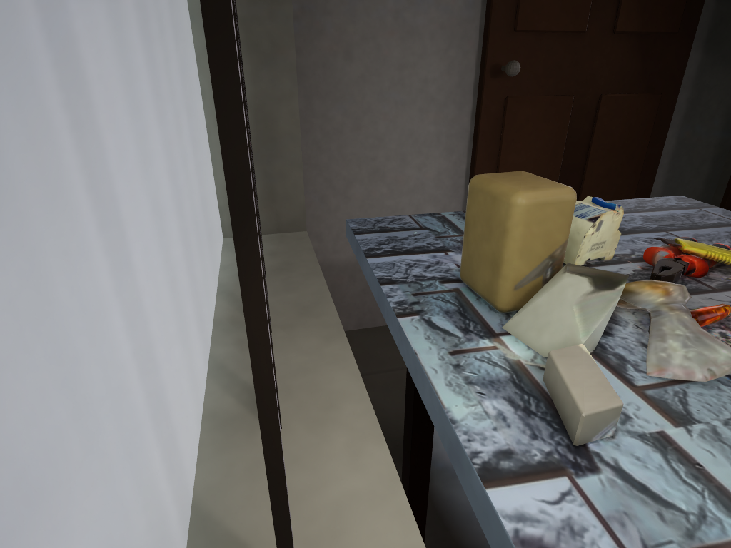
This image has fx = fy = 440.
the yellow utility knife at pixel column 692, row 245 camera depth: 53.7 centimetres.
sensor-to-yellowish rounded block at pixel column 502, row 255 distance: 43.2 centimetres.
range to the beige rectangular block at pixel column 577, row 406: 29.6 centimetres.
